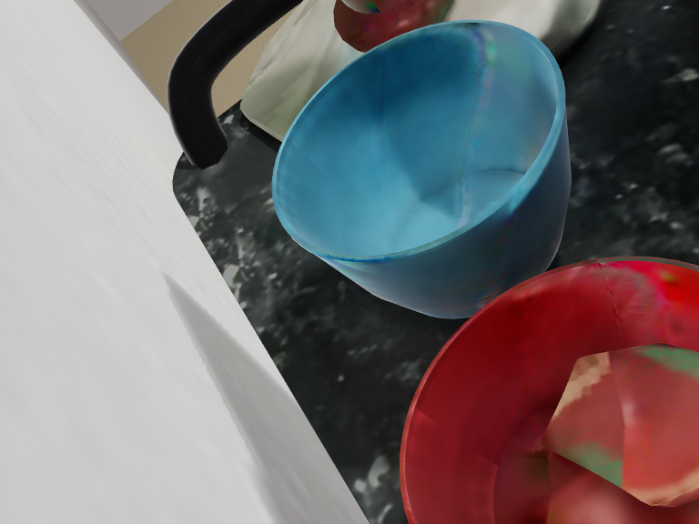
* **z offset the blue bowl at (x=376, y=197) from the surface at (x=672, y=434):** 13.1 centimetres
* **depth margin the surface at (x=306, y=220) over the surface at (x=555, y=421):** 7.0 centimetres
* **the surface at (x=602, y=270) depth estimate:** 28.3 centimetres
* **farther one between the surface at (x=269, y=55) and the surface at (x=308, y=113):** the surface at (x=269, y=55)
